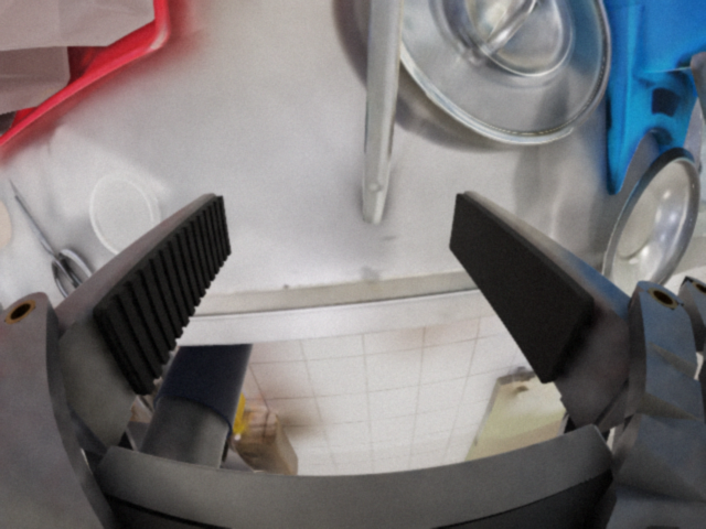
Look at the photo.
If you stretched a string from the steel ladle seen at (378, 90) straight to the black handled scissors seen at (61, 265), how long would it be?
About 38.3 centimetres.
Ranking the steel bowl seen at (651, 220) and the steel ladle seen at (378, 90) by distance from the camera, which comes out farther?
The steel bowl.
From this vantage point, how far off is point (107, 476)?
About 1.5 centimetres.
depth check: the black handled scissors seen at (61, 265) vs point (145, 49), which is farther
The black handled scissors seen at (61, 265).
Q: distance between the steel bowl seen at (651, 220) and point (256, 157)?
About 48.7 centimetres.
